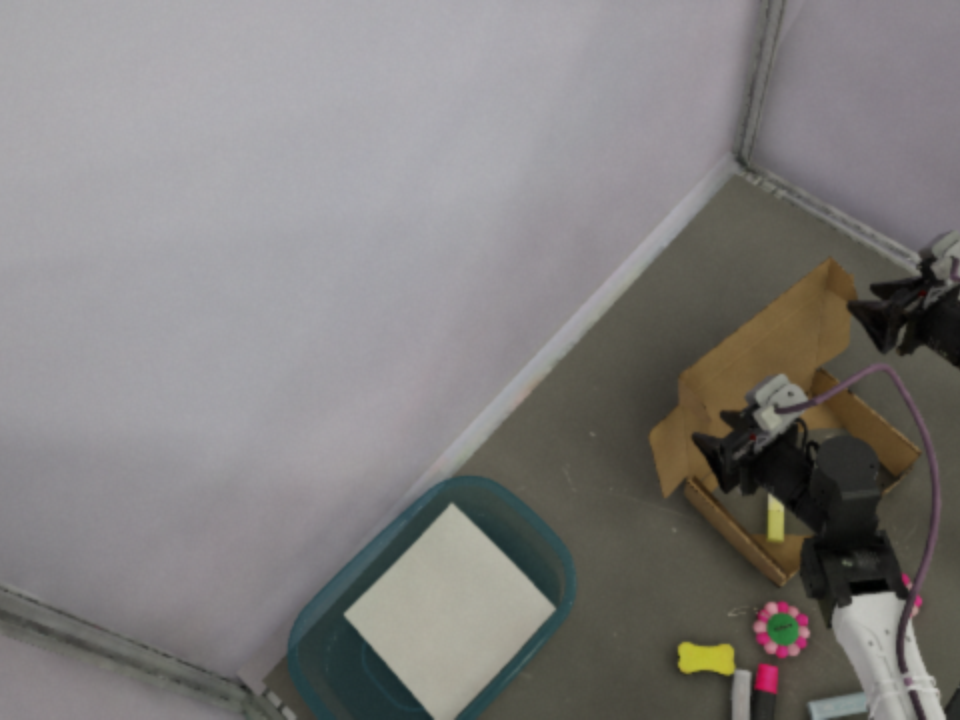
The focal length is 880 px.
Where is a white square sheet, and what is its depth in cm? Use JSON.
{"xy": [437, 603], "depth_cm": 119.2}
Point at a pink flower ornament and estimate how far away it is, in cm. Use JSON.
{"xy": [773, 635], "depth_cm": 115.2}
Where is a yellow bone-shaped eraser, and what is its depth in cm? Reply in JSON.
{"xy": [711, 655], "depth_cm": 114.3}
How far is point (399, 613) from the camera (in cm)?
119.0
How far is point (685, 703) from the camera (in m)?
1.135
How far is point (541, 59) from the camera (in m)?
0.928
